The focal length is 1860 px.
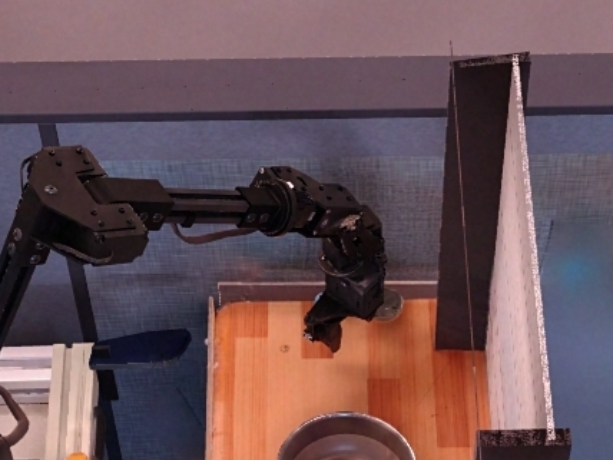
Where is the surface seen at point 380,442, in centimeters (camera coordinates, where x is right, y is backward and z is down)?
(6.4, -162.4, 18.5)

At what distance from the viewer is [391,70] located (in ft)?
5.33

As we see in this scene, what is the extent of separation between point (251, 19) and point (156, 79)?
108.5 cm

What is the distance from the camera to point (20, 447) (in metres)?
1.72

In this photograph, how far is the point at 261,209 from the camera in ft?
4.86

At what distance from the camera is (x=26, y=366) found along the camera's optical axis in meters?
1.74

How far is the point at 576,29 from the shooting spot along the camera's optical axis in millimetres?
2668

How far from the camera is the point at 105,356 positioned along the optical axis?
1713 millimetres

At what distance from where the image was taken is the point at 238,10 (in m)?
2.71

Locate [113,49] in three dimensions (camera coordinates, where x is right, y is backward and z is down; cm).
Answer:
(-27.4, -266.4, -25.7)

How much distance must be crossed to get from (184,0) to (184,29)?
0.188 ft

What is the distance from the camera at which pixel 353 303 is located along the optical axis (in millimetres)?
1622
